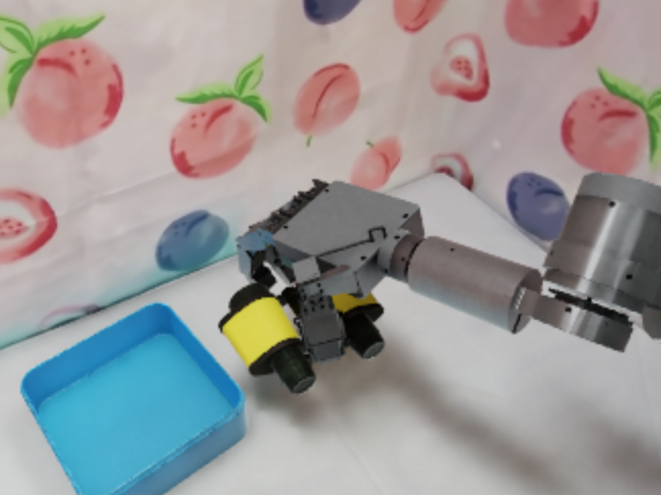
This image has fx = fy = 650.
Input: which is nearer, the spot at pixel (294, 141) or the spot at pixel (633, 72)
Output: the spot at pixel (633, 72)
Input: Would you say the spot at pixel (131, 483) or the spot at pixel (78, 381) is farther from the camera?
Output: the spot at pixel (78, 381)
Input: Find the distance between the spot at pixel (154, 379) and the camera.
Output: about 29.4 inches
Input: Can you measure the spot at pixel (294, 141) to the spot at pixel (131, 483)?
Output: about 17.1 inches
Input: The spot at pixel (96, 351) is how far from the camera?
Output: about 28.9 inches
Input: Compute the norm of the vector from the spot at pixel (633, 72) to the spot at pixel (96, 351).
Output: about 26.0 inches
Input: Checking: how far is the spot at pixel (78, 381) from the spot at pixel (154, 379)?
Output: about 3.5 inches
